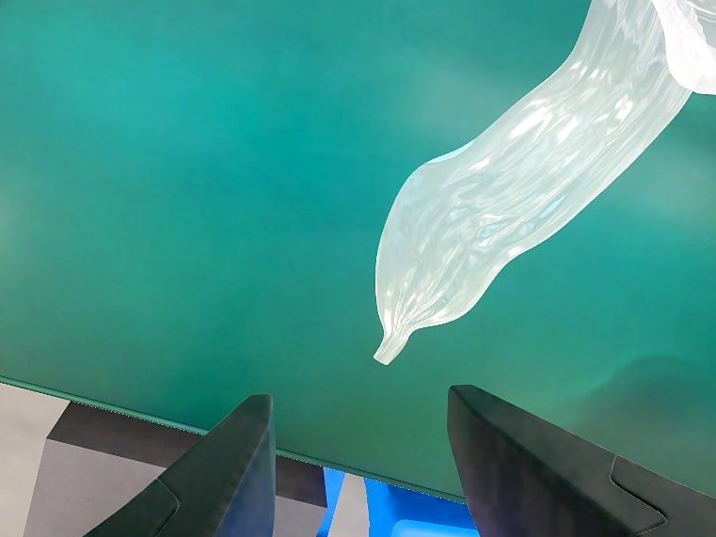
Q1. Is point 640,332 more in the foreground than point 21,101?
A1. No.

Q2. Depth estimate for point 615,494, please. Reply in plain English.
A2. Maybe 2.6 inches.

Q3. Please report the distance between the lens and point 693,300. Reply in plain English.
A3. 11.1 inches from the camera.

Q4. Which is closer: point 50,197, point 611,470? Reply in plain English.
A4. Point 611,470 is closer to the camera.

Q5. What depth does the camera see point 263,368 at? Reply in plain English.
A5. Somewhere near 10.5 inches.

